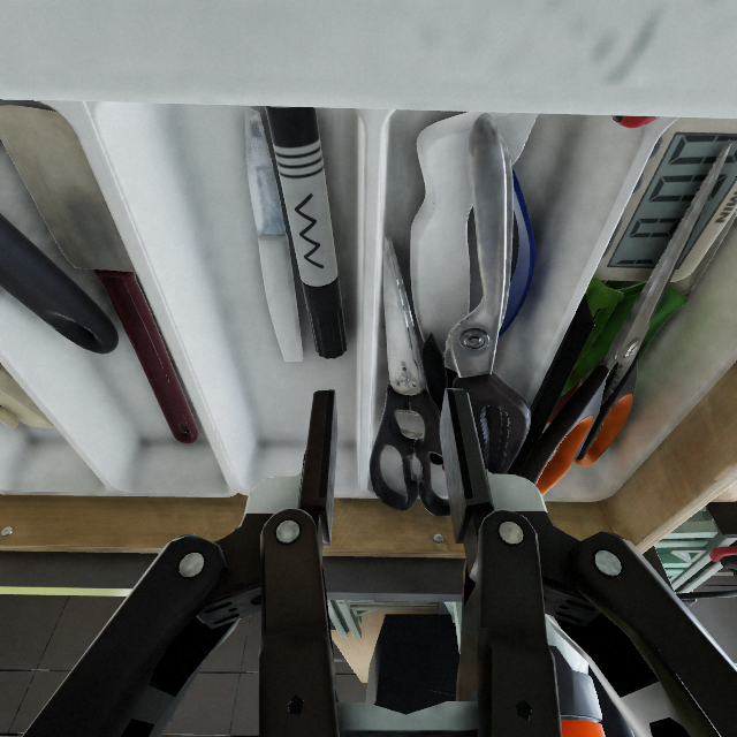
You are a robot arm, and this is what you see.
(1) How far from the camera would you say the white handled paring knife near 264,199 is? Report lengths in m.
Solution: 0.201m
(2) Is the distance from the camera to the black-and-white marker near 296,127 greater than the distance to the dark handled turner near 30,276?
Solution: No
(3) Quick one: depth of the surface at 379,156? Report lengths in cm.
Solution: 14.9cm
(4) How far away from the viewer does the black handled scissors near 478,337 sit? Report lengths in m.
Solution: 0.208m
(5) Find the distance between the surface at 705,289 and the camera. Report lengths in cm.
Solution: 23.0cm
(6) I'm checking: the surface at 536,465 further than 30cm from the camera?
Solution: No
